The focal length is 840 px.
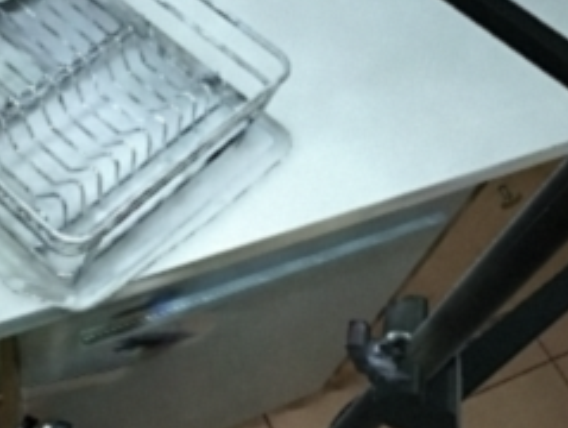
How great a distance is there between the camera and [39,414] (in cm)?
106.0

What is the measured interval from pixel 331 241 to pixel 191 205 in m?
0.222

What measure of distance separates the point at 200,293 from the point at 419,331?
0.531 meters

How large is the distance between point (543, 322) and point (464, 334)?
0.156m

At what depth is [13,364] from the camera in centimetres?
95.1

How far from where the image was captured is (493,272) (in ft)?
1.282

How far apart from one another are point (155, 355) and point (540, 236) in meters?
0.786

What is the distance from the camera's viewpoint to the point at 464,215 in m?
1.194

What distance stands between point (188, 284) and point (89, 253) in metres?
0.220

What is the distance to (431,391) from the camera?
47.8cm

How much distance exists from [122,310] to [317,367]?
677mm

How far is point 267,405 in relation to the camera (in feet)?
5.211

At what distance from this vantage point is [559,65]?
0.697 metres

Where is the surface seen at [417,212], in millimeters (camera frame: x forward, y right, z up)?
(1086, 168, 2)

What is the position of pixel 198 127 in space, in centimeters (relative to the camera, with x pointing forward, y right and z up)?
(93.4, -9.7, 9.7)

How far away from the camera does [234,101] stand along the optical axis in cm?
96.5

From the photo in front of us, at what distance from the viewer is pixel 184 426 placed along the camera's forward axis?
144.0cm

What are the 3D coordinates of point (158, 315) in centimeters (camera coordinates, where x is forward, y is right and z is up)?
(93.5, -14.2, -11.3)
